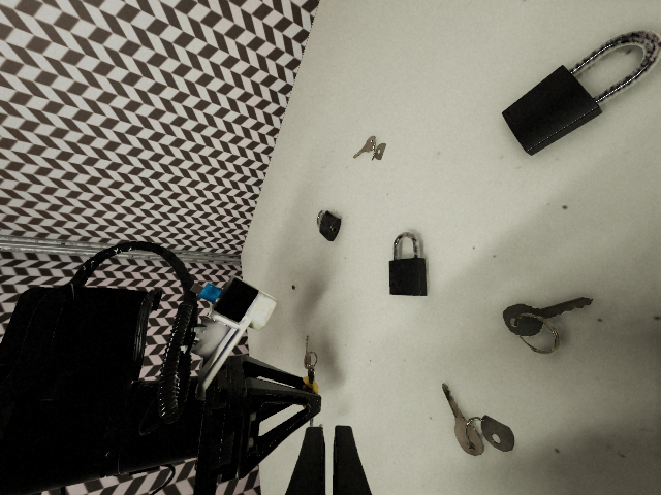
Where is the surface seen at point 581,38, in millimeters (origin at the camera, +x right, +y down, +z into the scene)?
(128, -107, 119)

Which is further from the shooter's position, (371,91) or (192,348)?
(371,91)

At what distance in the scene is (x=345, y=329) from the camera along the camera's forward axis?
0.867ft

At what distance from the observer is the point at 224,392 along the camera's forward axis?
0.173m

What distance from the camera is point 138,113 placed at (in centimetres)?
49.3

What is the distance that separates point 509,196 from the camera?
140 mm

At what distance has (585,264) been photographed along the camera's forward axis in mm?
111

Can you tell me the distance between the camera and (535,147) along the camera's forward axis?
124mm

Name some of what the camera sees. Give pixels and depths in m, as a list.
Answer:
- black padlock [407, 282]: 0.181 m
- key [533, 324]: 0.123 m
- keys [368, 144]: 0.258 m

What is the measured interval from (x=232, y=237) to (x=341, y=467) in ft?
2.685

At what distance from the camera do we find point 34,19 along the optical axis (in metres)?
0.372

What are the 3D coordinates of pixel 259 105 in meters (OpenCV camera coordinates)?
(-0.166, -0.333, 0.547)

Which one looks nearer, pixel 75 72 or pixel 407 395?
pixel 407 395

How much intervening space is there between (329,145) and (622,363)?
333 mm

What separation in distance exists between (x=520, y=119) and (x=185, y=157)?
66.4cm

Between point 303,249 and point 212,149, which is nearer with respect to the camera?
point 303,249

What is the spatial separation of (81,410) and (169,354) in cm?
6.5

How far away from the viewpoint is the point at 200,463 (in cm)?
15.1
